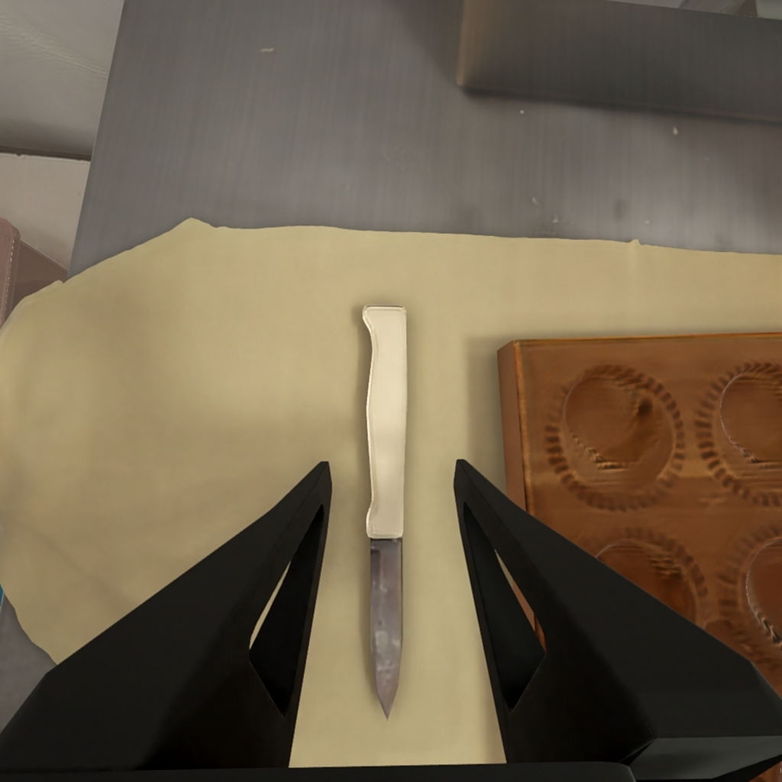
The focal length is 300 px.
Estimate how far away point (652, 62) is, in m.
0.170
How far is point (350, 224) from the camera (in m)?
0.156
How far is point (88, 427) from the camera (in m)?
0.140
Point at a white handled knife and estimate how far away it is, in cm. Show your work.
Position in the image: (390, 422)
Endpoints: (384, 304), (390, 710)
Span in the image = √((390 − 384)² + (710 − 304)²) = 406 px
True span ≈ 17.5 cm
Distance from the camera = focal length × true span / span in the image = 300 × 17.5 / 406 = 12.9 cm
